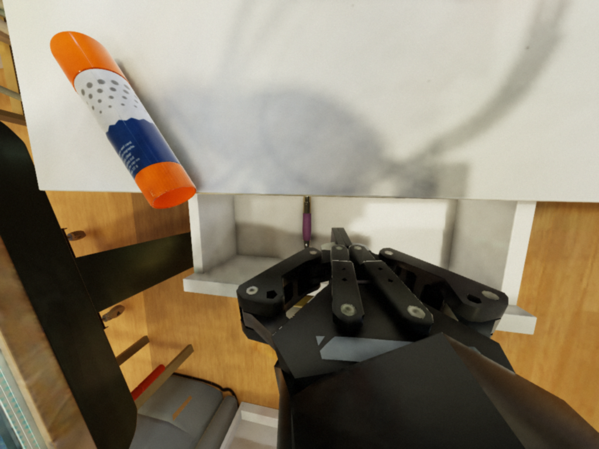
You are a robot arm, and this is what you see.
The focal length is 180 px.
> Estimate the camera's range to pixel [176, 344]. [mm] Return JSON.
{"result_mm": 1140}
> Tell me how far it is between pixel [505, 34] and the purple pen at [307, 201]. [mm] Return JSON.
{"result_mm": 189}
> I want to know how far pixel [488, 2] is from pixel [16, 254]. [mm] Return JSON.
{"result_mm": 523}
> From where the camera sits, does pixel [505, 34] lie nearer than the purple pen at [307, 201]? Return JSON.
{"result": true}
> am i right that pixel [488, 2] is further from camera than pixel [179, 325]
Return JSON.
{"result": false}
> Determine whether pixel [555, 133] is positioned at a distance of less than 170 mm from the camera. Return JSON.
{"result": true}
> At what distance from the camera does pixel [16, 254] appear (mm)? Return JSON.
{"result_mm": 251}
